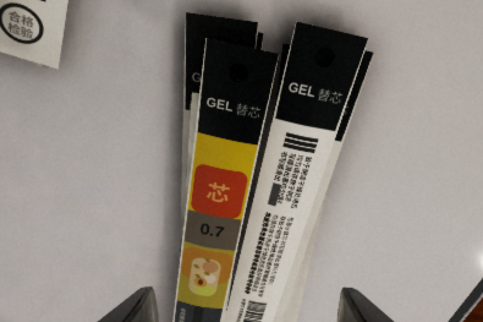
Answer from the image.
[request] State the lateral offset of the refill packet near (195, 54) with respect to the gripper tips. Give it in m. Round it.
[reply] left by 0.02 m
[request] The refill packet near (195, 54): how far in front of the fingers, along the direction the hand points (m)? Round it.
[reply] 0.07 m
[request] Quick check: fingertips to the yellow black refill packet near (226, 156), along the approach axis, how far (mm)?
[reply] 65 mm
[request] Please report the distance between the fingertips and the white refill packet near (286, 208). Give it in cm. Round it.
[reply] 7 cm
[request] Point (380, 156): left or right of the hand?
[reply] right
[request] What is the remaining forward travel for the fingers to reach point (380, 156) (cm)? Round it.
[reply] 8 cm
